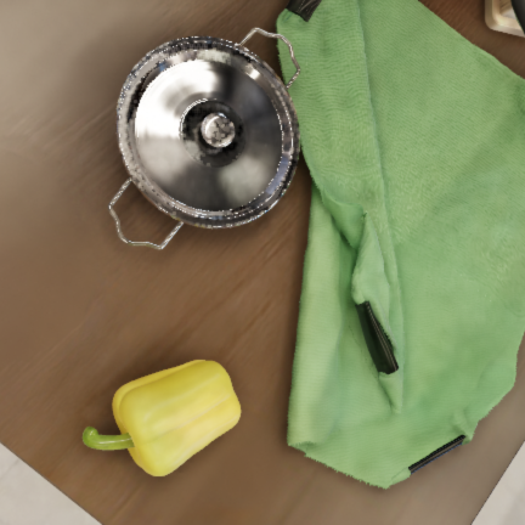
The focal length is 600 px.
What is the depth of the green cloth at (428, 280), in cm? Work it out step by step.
Actual size: about 29.9 cm
Edge pixels: (420, 3), (434, 459)
Size in pixels = sqrt((434 - 420)^2 + (459 - 3)^2) = 456 px
Distance from the camera = focal length * actual size / size in pixels = 600 * 29.9 / 456 = 39.3 cm
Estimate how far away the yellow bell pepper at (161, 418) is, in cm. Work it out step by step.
Actual size: about 6.3 cm
Edge pixels: (119, 449), (225, 371)
Size in pixels = sqrt((225 - 119)^2 + (449 - 371)^2) = 132 px
Distance from the camera = focal length * actual size / size in pixels = 600 * 6.3 / 132 = 28.6 cm
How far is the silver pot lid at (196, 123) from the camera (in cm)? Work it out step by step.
Actual size: about 9.8 cm
Edge pixels: (139, 66), (276, 202)
Size in pixels = sqrt((276 - 139)^2 + (202 - 66)^2) = 193 px
Distance from the camera = focal length * actual size / size in pixels = 600 * 9.8 / 193 = 30.5 cm
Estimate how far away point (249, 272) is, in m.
0.347
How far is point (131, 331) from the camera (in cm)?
32.1
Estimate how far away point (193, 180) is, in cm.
30.6
